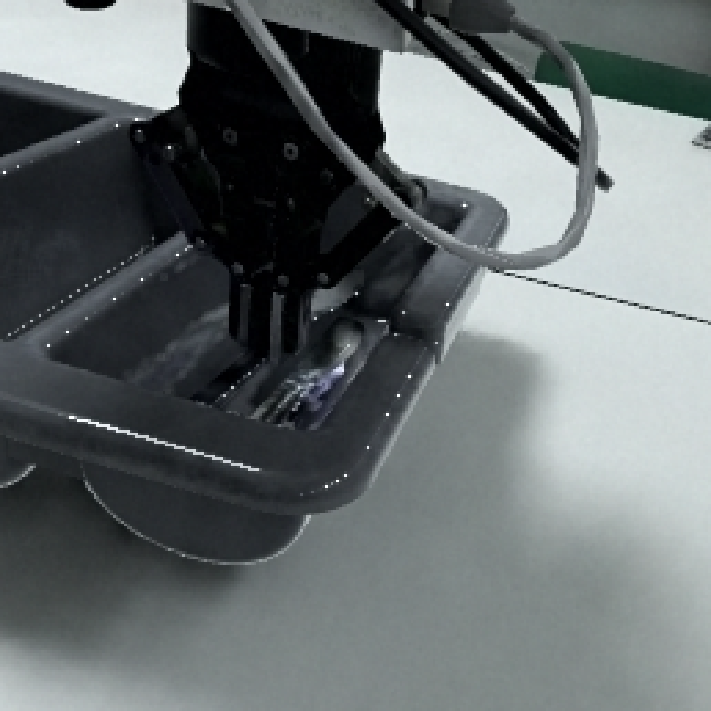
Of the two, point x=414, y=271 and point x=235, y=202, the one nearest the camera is point x=235, y=202.
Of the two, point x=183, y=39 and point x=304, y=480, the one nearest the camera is point x=304, y=480.
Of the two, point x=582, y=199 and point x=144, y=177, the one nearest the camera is point x=582, y=199.
